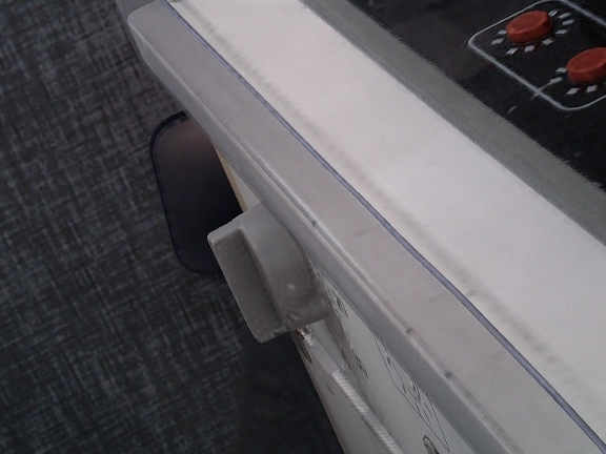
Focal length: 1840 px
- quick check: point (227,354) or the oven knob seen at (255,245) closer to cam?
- the oven knob seen at (255,245)
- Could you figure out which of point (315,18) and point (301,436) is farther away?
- point (301,436)
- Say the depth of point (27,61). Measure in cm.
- 71 cm
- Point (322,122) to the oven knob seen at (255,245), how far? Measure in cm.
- 6 cm
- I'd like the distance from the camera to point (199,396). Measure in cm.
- 78 cm
